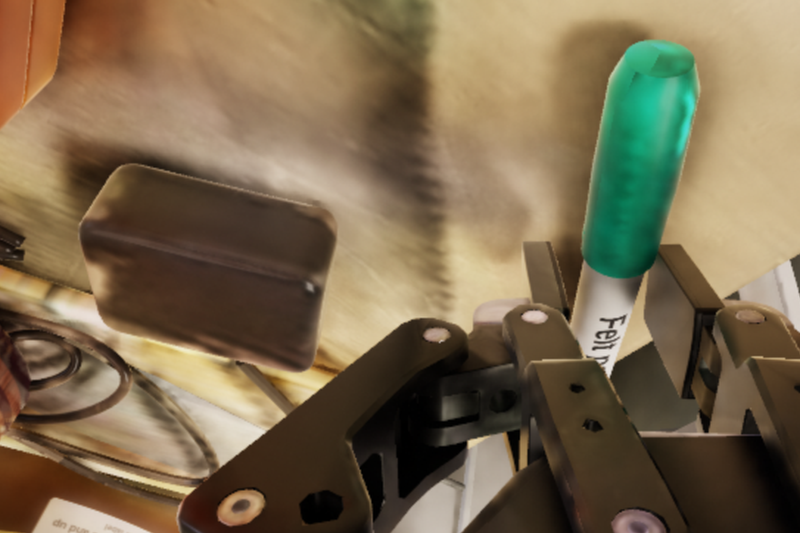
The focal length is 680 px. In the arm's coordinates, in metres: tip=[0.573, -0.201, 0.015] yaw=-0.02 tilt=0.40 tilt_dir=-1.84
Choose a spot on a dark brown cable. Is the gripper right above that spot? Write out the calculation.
Dark brown cable: pixel (37, 329)
Going straight down, the gripper lands at: (596, 259)
Gap right in the picture ≈ -0.164 m
Gap up in the picture ≈ -0.034 m
Picture right, in the arm's axes = (cos(yaw), sin(yaw)) = (cos(-0.02), sin(-0.02)) = (1.000, -0.020)
Picture up, in the arm's axes = (-sin(yaw), cos(yaw)) = (0.020, 1.000)
Move = gap right × picture right + gap up × picture up = -0.164 × (1.000, -0.020) + (-0.034) × (0.020, 1.000) = (-0.165, -0.031) m
Goal = tip + move = (0.573, -0.201) + (-0.165, -0.031) = (0.408, -0.232) m
Distance to move = √((-0.165)² + (-0.031)²) = 0.168 m
Lined up (within 0.02 m)? 0.168 ≥ 0.02, so no
